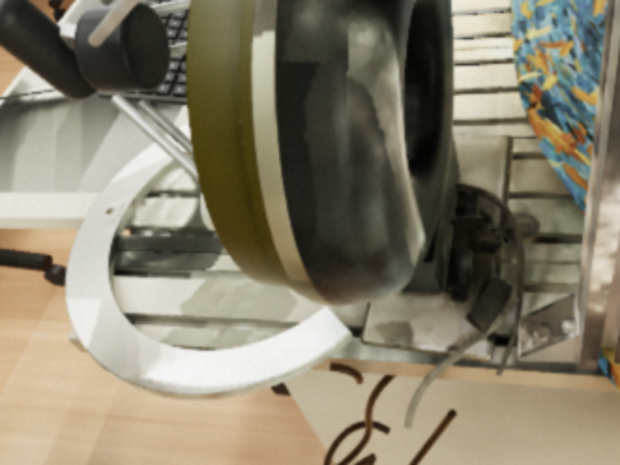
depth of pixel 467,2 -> Roughly 0.637 m
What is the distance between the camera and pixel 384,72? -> Roughly 0.270 m
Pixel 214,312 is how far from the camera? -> Roughly 0.473 m
